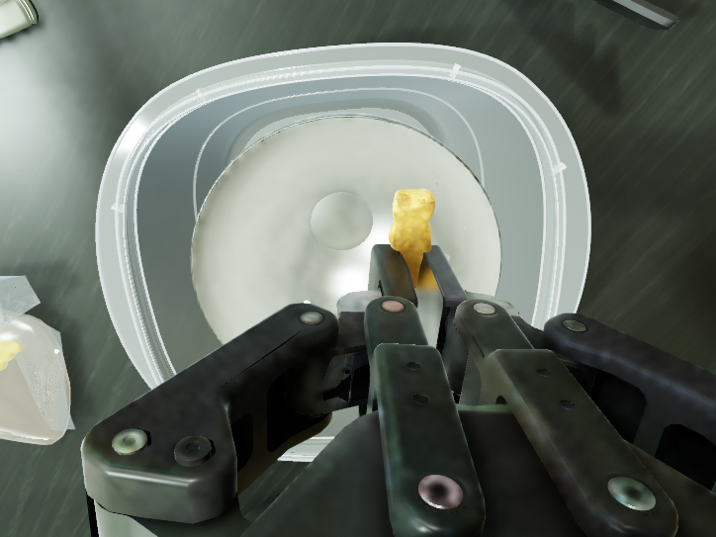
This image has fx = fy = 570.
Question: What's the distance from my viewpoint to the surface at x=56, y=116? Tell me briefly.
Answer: I'd say 25.4cm.

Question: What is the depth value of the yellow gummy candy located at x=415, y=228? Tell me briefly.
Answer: Roughly 15.9cm from the viewpoint.

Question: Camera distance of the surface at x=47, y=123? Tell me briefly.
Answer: About 25.5cm from the camera.

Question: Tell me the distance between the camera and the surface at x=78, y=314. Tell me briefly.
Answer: The camera is 29.8cm from the surface at x=78, y=314.

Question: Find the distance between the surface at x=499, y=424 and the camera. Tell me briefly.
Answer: Looks like 9.8cm.

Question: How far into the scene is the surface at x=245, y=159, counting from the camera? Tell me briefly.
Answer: About 22.6cm from the camera.

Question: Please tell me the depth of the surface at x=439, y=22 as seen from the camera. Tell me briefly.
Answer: Maybe 24.8cm.

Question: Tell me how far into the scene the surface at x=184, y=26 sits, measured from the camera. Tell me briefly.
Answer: About 24.2cm from the camera.

